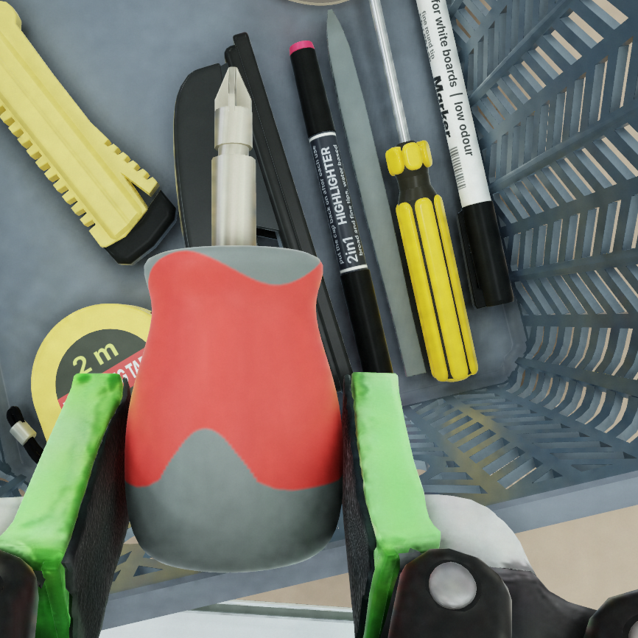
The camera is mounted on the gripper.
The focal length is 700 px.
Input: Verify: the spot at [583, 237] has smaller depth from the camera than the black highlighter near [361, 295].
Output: yes
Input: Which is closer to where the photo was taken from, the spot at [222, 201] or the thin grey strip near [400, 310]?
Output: the spot at [222, 201]
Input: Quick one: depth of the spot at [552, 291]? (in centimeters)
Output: ~24.2 centimetres
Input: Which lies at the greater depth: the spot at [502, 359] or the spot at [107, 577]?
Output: the spot at [502, 359]
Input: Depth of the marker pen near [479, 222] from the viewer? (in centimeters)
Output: ~25.7 centimetres
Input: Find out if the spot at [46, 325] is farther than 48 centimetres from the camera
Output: no
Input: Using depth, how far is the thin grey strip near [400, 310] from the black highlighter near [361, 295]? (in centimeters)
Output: ~1.9 centimetres
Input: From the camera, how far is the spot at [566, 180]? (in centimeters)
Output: ~20.8 centimetres
